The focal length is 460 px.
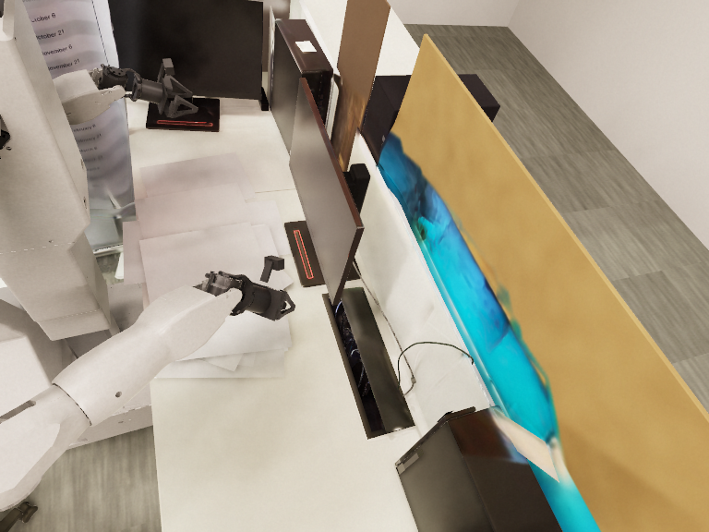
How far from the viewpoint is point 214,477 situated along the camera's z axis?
93.1cm

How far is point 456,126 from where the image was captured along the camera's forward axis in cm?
84.9

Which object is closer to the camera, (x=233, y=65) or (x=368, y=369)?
(x=368, y=369)

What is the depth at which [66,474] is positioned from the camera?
1.519 meters

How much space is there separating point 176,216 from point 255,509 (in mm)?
796

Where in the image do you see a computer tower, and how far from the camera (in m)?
[500, 494], 0.688 m

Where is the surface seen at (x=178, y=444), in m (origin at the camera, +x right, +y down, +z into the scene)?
(-0.369, 0.375, 0.955)

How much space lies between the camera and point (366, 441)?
102.9 cm

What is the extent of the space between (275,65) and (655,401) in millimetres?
1382

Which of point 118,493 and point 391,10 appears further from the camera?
point 391,10

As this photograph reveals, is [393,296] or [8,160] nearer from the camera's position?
[8,160]

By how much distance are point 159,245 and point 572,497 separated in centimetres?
108.2

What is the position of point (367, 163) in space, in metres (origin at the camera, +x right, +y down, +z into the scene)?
(0.035, -0.265, 1.182)

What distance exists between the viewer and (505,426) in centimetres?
75.2

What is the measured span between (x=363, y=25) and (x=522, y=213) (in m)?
0.697

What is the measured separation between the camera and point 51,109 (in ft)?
2.714

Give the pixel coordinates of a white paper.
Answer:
(268, 367)

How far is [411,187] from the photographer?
110.2 centimetres

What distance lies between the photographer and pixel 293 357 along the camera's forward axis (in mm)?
1115
